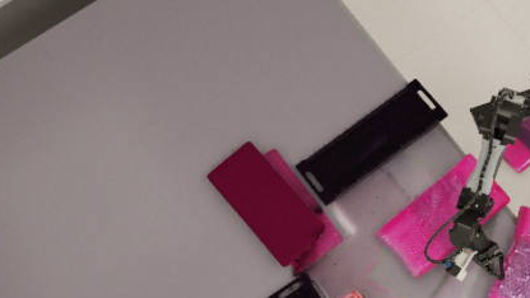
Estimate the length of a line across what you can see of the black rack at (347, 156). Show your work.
Actual size ≈ 15.5 cm
Opposite edges: (358, 122), (387, 162)
Size in pixels = √((387 − 358)² + (162 − 122)²) = 49 px
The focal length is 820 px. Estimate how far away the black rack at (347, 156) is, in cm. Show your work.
Depth = focal length × actual size / size in pixels = 820 × 15.5 / 49 = 259.4 cm
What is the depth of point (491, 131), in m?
2.02
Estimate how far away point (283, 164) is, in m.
2.46
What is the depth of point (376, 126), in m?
2.48
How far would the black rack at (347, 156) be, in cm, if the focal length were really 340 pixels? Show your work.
Depth = focal length × actual size / size in pixels = 340 × 15.5 / 49 = 107.6 cm
